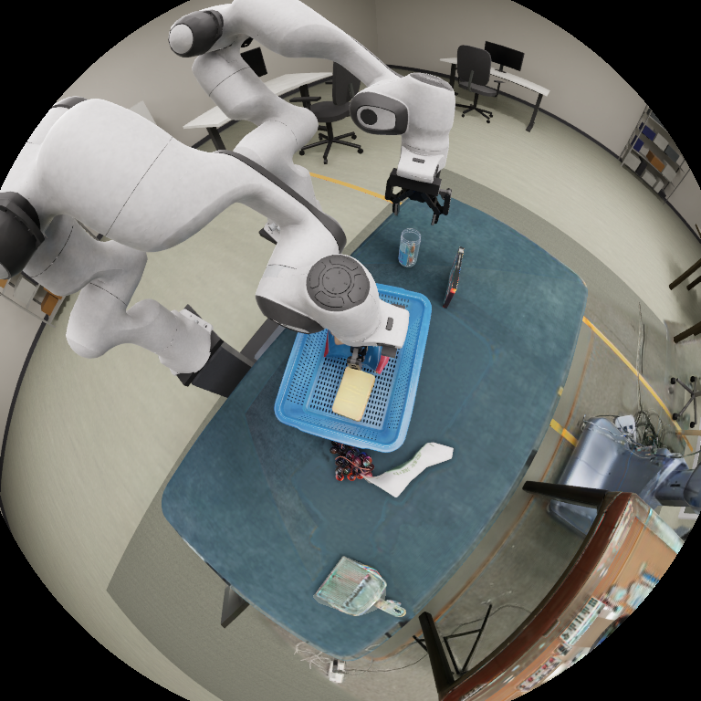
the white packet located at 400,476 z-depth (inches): 20.4
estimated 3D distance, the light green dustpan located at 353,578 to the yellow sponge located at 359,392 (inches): 17.3
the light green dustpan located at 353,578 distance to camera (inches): 17.4
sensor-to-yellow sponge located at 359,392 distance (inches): 22.9
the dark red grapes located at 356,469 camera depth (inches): 21.1
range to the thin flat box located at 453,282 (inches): 22.8
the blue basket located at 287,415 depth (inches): 20.1
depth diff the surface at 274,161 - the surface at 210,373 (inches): -10.1
